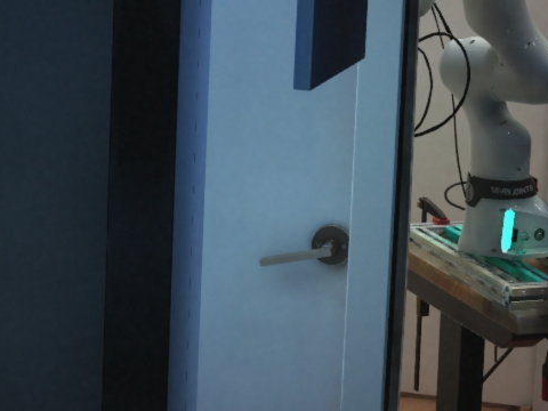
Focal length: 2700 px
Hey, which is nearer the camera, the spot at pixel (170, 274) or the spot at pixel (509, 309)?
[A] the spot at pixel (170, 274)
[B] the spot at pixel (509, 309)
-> [A]
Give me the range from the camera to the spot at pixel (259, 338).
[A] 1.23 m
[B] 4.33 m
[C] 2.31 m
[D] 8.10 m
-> [B]
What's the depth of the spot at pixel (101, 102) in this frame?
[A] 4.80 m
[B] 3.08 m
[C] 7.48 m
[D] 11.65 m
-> [B]
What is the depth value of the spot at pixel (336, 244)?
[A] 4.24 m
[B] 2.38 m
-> [A]
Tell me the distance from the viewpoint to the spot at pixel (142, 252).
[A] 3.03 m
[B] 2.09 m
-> [A]
